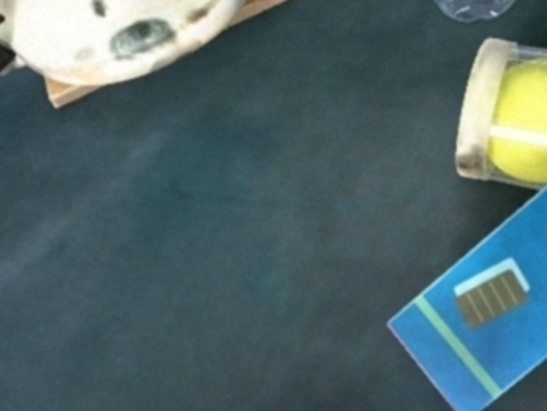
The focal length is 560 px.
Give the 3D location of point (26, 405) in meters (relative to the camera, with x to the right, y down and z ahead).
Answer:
(-0.128, 0.106, 0.324)

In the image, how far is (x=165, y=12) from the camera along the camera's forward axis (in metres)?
0.386

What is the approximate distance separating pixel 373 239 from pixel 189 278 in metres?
0.109

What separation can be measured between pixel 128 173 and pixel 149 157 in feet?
0.057

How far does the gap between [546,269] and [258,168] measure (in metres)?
0.205

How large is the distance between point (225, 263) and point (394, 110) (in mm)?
144

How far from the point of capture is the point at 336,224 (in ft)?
1.064

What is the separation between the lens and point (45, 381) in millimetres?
329

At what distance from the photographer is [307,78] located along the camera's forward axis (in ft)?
1.301

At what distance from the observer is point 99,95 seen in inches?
17.77

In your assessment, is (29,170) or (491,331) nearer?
(491,331)

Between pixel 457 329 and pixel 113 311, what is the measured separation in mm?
205

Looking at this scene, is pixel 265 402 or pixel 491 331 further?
pixel 265 402

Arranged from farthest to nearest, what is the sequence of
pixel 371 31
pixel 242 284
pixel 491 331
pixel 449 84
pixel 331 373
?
pixel 371 31, pixel 449 84, pixel 242 284, pixel 331 373, pixel 491 331

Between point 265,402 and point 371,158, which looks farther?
point 371,158

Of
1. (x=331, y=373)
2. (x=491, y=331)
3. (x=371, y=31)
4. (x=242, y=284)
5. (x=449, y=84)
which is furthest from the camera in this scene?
(x=371, y=31)

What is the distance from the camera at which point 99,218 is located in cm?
38.2

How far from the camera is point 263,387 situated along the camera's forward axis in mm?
287

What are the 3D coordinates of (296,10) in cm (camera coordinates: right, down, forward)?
(1.9, -15.4, 44.1)

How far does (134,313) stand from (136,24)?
188 mm

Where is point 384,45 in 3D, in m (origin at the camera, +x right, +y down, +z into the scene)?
(0.080, -0.114, 0.391)

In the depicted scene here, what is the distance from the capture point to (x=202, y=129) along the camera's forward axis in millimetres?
399

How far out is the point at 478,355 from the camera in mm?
210
